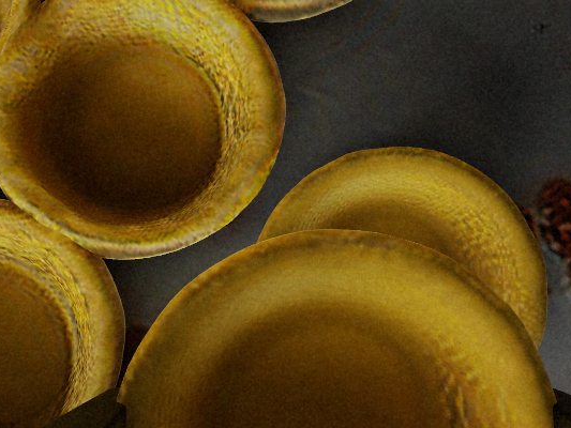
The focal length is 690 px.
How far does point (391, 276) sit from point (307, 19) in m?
0.09

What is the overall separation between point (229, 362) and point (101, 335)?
0.148ft

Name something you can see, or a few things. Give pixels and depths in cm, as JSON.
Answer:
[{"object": "yellow tart shell", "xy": [116, 166], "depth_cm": 16.4}]

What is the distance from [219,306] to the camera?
100mm

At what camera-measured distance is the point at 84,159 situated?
6.47 inches

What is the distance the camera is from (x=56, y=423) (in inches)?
3.45

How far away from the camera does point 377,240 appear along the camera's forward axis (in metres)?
0.10

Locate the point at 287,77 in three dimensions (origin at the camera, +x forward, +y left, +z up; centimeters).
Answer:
(17.1, -0.1, 3.4)

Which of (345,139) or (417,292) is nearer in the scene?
(417,292)

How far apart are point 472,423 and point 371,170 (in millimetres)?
61

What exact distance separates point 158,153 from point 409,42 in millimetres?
68

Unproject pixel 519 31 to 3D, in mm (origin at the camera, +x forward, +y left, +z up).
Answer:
(173, -58, 45)

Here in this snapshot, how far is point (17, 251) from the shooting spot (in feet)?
0.52

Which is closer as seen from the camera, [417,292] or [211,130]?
[417,292]

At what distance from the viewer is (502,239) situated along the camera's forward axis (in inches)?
5.96

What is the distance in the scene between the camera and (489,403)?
10.5cm

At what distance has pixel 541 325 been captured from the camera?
0.482 ft
